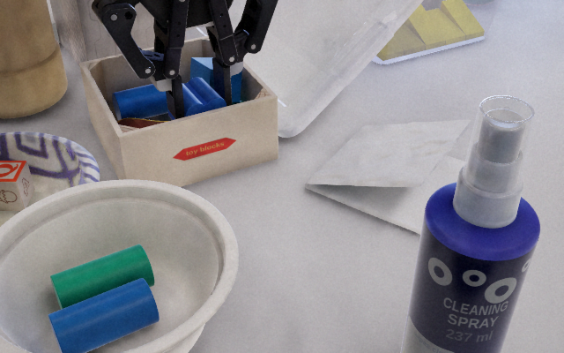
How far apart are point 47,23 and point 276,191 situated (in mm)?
267

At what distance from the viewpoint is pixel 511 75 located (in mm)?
681

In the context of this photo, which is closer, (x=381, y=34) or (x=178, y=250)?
(x=178, y=250)

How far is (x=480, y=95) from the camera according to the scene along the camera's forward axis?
64.8 cm

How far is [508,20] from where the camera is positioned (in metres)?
0.790

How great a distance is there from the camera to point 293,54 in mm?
618

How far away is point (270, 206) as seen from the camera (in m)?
0.511

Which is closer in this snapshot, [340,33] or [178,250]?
[178,250]

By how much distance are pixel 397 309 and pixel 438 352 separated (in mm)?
108

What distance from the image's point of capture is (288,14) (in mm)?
648

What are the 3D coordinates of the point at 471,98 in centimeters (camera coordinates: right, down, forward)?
(18.8, -7.7, 64.4)

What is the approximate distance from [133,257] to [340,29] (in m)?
0.299

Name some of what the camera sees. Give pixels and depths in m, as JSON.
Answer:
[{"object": "blue spray bottle", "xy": [497, 240], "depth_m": 0.278}, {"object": "folded white paper", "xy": [395, 181], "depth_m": 0.476}, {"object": "blue block", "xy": [88, 335], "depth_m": 0.377}]

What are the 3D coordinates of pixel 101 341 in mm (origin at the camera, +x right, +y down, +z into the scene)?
(-106, 96, 383)

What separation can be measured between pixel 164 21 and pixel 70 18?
24.8cm

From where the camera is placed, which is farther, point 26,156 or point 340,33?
point 340,33

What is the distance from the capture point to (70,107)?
629mm

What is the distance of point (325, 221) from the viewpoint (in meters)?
0.497
